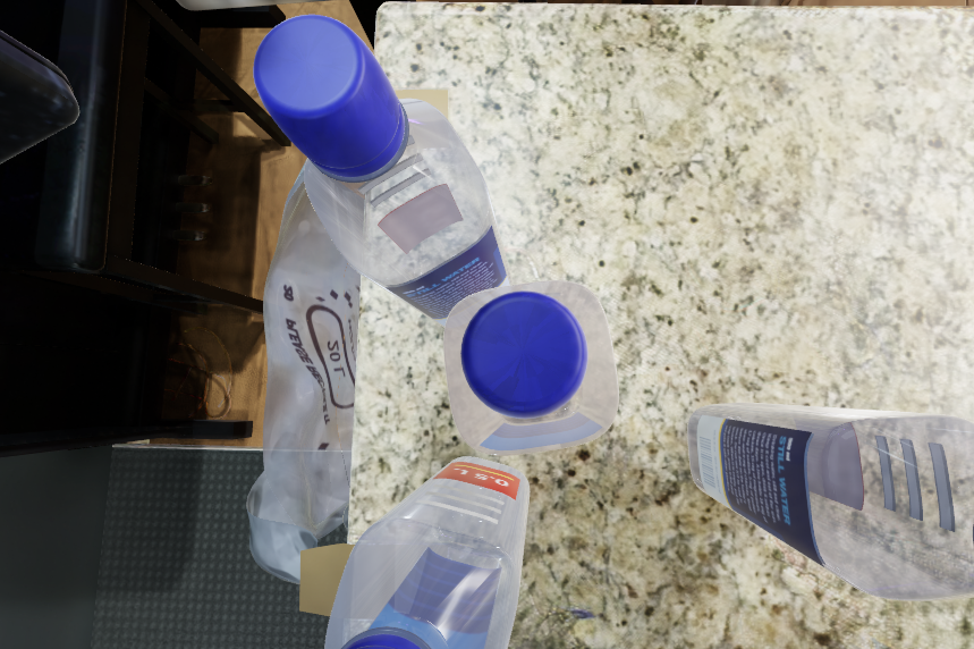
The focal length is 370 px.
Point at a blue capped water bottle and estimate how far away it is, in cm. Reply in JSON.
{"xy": [398, 574], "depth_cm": 11.2}
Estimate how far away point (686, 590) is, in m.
0.247
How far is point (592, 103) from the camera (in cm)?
27.7
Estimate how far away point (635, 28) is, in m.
0.282
